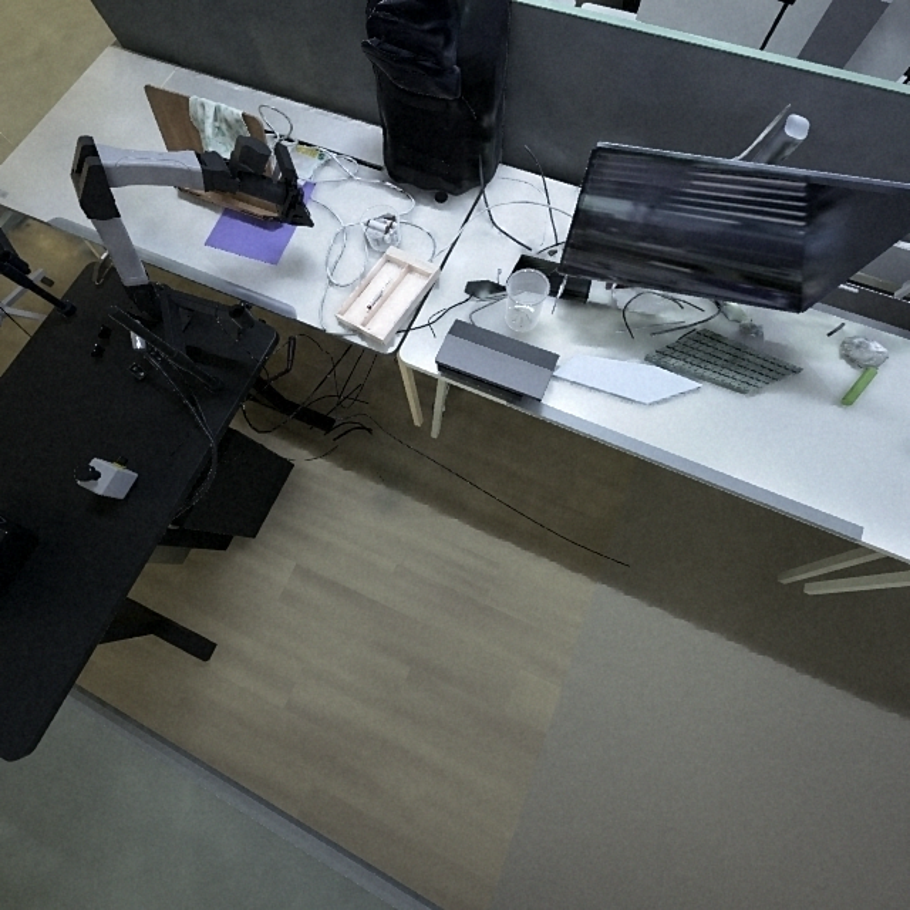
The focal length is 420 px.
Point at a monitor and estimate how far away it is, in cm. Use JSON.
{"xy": [683, 209], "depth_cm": 85.8}
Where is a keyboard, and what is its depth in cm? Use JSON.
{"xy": [715, 359], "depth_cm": 111.3}
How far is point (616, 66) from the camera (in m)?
1.005
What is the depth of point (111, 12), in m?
1.472
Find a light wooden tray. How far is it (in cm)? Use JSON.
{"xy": [405, 295], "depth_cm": 121.9}
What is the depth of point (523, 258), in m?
1.227
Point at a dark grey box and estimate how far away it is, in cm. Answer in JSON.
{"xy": [512, 367], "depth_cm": 110.1}
